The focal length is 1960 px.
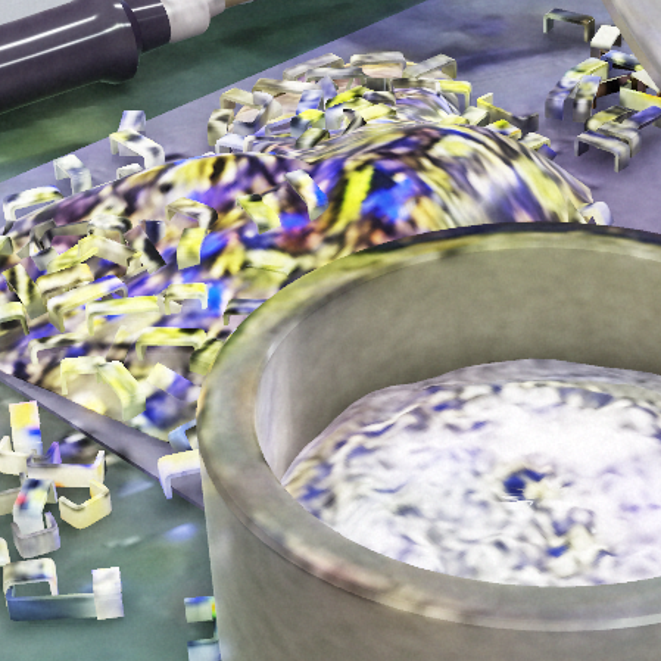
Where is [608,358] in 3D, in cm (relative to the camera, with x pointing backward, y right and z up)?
(-32.8, 4.7, -0.5)

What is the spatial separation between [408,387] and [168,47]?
19.3cm

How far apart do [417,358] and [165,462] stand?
47 mm

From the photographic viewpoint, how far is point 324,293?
309 mm

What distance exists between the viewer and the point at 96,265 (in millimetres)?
390

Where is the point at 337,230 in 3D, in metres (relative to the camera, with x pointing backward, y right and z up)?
(-0.374, 0.001, 0.019)

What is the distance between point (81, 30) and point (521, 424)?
0.194 m

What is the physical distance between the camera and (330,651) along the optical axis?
0.258 metres

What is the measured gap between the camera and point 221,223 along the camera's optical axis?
0.386 metres

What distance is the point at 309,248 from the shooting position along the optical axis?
37.4 cm

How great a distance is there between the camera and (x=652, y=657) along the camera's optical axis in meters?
0.245

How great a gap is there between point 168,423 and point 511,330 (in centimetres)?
6.6

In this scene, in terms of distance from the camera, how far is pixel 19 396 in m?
0.369

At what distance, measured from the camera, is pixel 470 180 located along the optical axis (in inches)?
15.17
